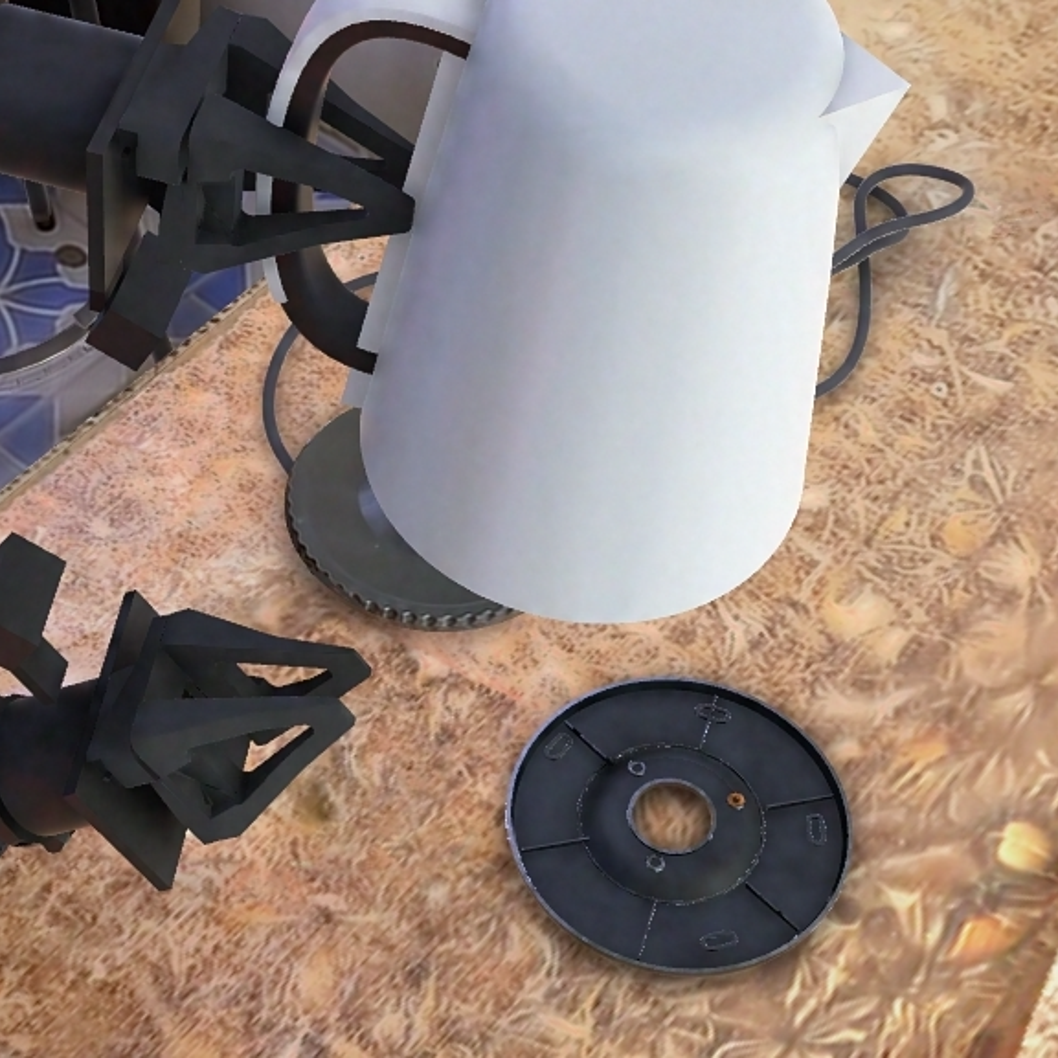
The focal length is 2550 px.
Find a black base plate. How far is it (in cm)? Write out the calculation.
Position in the image: (662, 926)
Edges: (507, 826), (852, 826)
Span in the image = 852 − 507 = 345 px
Real span ≈ 16.4 cm
Distance = focal length × real span ÷ span in the image = 2550 × 16.4 ÷ 345 = 121.2 cm
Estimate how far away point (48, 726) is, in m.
1.003
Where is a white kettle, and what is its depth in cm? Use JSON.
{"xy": [623, 199], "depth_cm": 76.3}
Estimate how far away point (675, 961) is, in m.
1.170
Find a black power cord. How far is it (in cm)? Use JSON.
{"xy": [878, 236], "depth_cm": 141.6}
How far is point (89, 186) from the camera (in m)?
0.834
